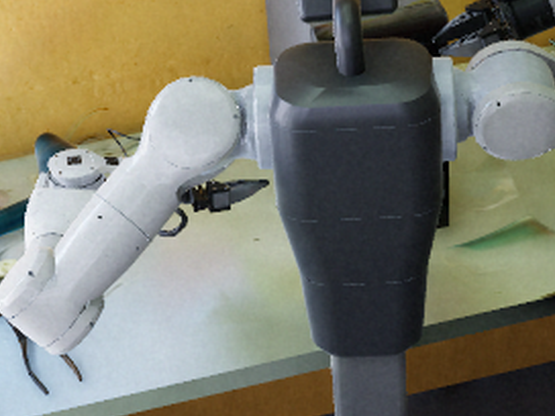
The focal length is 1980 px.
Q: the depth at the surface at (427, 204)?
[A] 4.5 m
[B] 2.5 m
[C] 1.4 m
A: [B]
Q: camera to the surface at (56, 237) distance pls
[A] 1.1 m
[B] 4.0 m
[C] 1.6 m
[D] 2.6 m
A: [D]
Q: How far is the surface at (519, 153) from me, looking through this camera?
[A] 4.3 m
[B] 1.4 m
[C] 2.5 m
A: [C]
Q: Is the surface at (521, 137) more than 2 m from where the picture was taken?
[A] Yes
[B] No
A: [A]
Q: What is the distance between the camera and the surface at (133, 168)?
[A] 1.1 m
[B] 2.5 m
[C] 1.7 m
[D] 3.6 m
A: [B]
